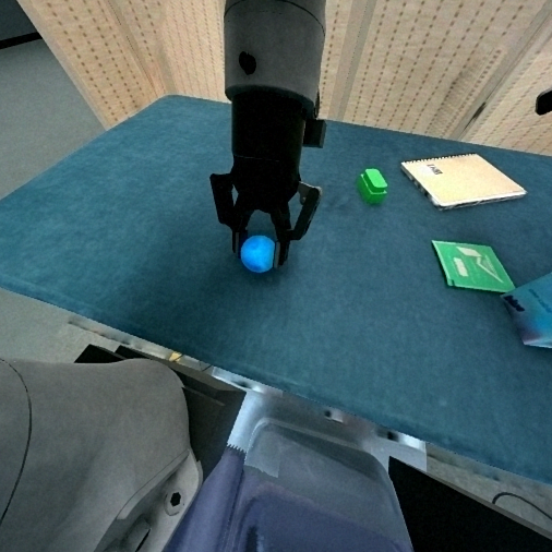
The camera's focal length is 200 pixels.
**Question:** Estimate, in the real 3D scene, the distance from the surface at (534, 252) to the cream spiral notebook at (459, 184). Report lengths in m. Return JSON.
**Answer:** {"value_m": 0.181}

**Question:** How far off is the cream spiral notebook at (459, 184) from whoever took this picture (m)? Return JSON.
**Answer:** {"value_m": 0.419}

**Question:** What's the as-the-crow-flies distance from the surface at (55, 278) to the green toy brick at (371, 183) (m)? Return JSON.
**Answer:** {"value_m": 0.549}

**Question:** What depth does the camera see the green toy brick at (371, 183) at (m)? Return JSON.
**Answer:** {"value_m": 0.378}

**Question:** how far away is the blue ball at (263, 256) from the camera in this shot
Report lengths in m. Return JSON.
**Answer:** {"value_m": 0.248}

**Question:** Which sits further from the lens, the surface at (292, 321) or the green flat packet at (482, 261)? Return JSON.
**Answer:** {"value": "green flat packet at (482, 261)"}

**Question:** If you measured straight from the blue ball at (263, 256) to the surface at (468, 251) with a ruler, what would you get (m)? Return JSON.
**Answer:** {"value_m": 0.351}

